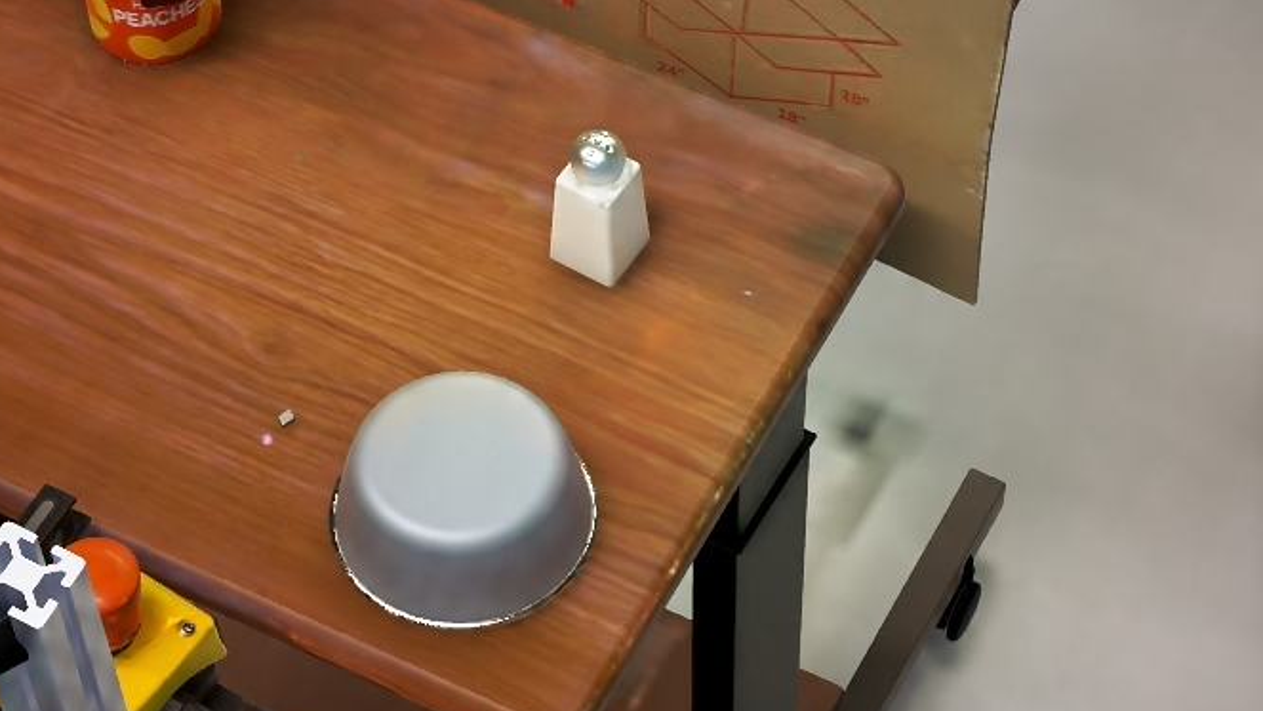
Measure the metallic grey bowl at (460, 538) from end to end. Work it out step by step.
Physical span ≈ 11.5 cm
Edge pixels: (345, 574), (567, 438)
Span in pixels = √((567 - 345)² + (574 - 438)²) = 260 px
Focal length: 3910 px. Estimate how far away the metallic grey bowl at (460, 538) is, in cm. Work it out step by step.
Depth = focal length · physical span / span in pixels = 3910 · 11.5 / 260 = 172.9 cm
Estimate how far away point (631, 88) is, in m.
1.86
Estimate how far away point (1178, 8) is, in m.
2.87
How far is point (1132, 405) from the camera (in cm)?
266.7
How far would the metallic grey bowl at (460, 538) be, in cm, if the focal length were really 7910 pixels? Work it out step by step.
Depth = focal length · physical span / span in pixels = 7910 · 11.5 / 260 = 349.9 cm
